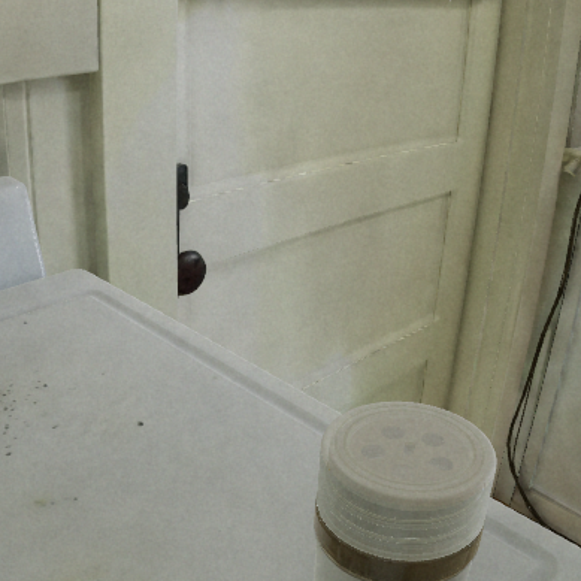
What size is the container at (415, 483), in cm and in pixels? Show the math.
Physical span ~ 4.1 cm
Edges: (318, 473), (491, 489)
Span in the image = sqrt((491 - 318)**2 + (489 - 473)**2) = 174 px
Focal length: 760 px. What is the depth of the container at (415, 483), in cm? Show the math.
Depth = focal length * physical span / span in the image = 760 * 4.1 / 174 = 17.9 cm
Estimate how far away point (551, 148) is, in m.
1.339
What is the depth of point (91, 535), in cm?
31.1
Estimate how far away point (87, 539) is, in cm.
30.8
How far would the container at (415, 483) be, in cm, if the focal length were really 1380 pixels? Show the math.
Depth = focal length * physical span / span in the image = 1380 * 4.1 / 174 = 32.5 cm
